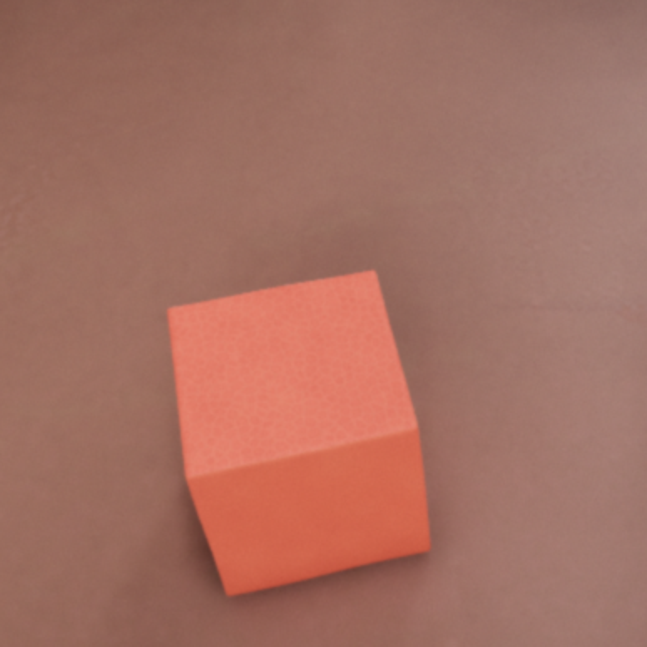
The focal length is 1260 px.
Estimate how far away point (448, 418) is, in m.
0.404
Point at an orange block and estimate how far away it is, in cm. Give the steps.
Location: (328, 371)
Edges: (269, 289), (326, 573)
Size in the image = sqrt((326 - 269)^2 + (573 - 289)^2) = 290 px
Physical size ≈ 8.3 cm
Distance = focal length * physical size / size in the image = 1260 * 8.3 / 290 = 36.1 cm
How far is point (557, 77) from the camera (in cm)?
52.4
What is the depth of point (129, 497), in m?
0.386
